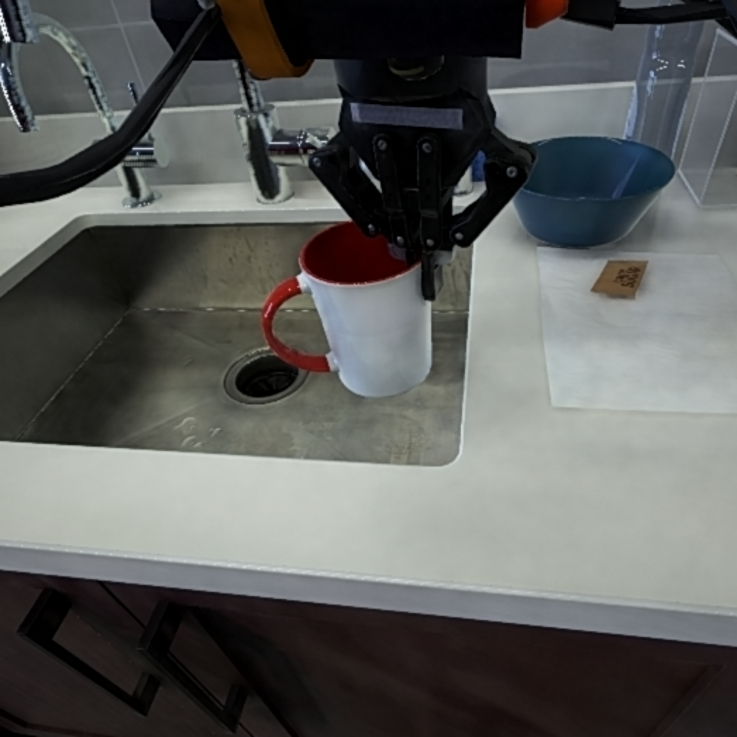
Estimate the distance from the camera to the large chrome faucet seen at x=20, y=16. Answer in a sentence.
I'd say 49.1 cm.
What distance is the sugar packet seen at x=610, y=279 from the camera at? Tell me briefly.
48.8 cm from the camera.
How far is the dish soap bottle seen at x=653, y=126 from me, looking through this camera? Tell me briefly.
Roughly 55.3 cm from the viewpoint.
